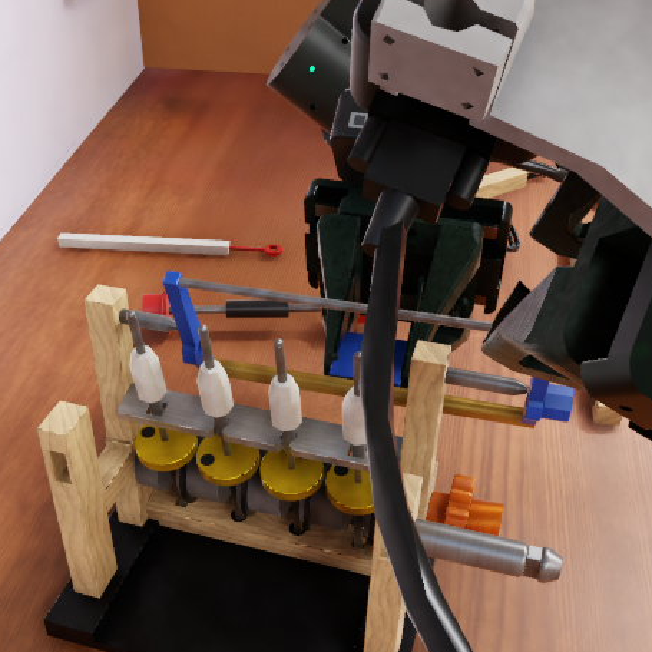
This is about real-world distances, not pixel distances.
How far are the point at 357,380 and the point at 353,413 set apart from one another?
1.7 centimetres

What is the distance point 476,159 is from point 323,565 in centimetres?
32.5

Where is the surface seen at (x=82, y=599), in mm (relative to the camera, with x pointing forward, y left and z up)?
(424, 119, -134)

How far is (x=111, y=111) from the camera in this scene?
0.984m

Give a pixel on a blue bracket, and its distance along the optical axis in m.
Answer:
[172,288], 0.354 m

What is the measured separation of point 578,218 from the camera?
25.5 cm

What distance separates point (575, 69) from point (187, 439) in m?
0.306

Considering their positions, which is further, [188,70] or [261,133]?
[188,70]

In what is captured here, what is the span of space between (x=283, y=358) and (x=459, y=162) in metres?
0.199

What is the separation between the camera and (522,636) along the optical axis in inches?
16.96

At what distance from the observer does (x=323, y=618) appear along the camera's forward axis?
428mm

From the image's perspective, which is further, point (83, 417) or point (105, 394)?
point (105, 394)

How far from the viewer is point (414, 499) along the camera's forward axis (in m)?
0.341

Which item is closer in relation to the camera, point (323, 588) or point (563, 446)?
point (323, 588)

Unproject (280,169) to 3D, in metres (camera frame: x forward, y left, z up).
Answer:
(0.869, 0.044, 0.147)

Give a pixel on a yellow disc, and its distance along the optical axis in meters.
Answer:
[227, 467], 0.415 meters

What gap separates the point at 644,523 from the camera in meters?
0.497

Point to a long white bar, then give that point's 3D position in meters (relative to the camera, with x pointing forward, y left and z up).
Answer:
[131,242], at (0.729, 0.158, 0.067)

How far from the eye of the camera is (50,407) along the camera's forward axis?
56.6 cm

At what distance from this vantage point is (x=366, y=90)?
0.599 feet
